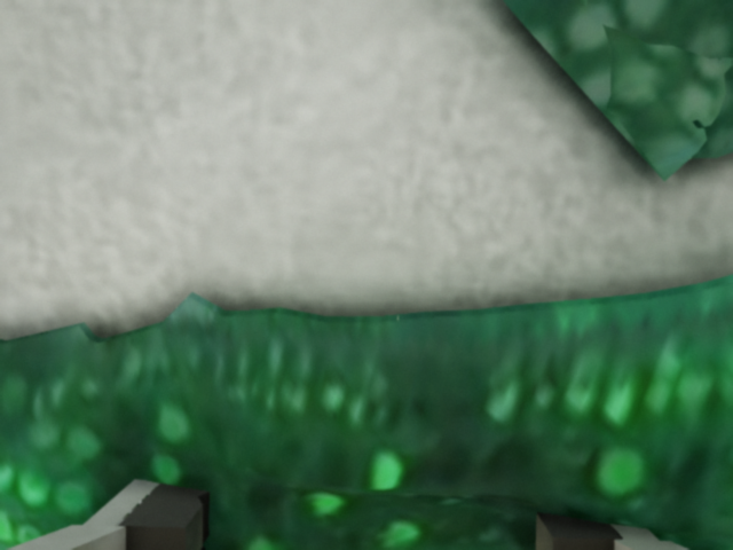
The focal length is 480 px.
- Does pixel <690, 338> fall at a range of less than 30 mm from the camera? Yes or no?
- no
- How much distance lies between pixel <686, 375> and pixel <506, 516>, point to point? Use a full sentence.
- The real-world distance between pixel <686, 375> and pixel <506, 516> is approximately 33 mm.
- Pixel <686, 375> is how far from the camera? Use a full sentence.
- Relative to the camera, pixel <686, 375> sits at a depth of 64 mm.
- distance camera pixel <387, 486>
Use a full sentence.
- From the viewpoint of this photo, pixel <387, 486> is 71 mm away.
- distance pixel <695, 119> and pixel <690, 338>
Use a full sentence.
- Between pixel <695, 119> and pixel <690, 338>, the distance is 33 mm.
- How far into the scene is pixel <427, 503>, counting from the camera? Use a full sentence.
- The range from the camera to pixel <427, 503> is 74 mm.
